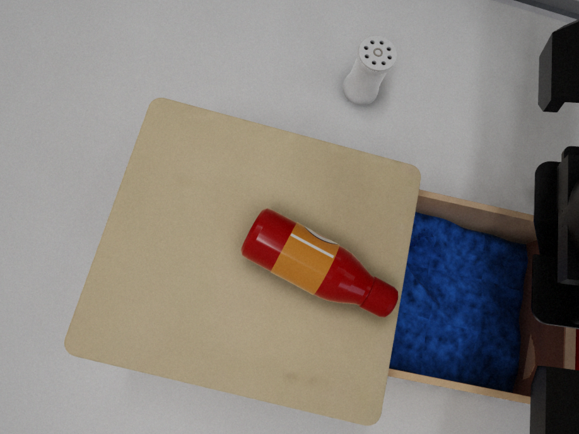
Along the viewing direction, how far away is the white shaker at pixel column 381, row 52?

0.357 m

Along the viewing direction, how far away is the spot at column 48, row 50?

0.389 m

Along the viewing direction, how far away is the spot at column 140, row 294?

0.250 m

Along the viewing direction, how far away is the spot at column 514, row 106?

0.423 m

Along the viewing direction, how far away is the spot at column 573, row 383?

0.169 m

Along the viewing direction, how far away is the spot at column 299, row 427?

0.338 m

